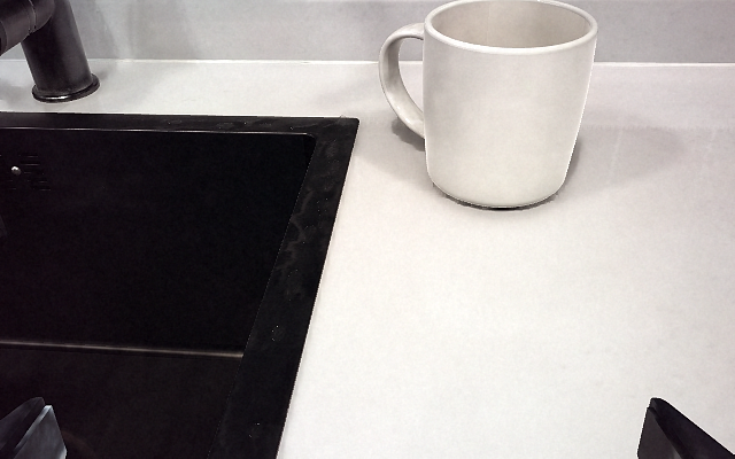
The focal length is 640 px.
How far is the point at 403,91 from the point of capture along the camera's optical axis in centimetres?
40.0

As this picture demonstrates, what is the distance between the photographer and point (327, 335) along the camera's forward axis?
0.910ft

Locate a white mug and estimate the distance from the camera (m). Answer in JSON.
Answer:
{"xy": [473, 75], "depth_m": 0.305}

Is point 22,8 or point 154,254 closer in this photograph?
point 22,8

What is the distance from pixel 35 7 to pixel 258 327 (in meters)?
0.31

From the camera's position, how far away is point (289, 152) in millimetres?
435

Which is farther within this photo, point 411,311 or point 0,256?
point 0,256

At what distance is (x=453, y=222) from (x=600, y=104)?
0.18 meters

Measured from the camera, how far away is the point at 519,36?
369 mm

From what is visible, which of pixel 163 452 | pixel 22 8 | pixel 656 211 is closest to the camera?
pixel 656 211

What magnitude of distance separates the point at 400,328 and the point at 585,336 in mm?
78

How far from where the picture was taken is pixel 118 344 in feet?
1.85

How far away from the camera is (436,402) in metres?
0.25

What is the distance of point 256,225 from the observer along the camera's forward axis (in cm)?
47.5

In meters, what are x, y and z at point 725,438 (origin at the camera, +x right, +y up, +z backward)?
(0.128, -0.075, -0.230)

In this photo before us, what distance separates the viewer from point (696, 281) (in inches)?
11.75

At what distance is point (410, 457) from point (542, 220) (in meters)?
0.16

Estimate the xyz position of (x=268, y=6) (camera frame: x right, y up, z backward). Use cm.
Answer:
(-7.9, 17.8, -51.2)
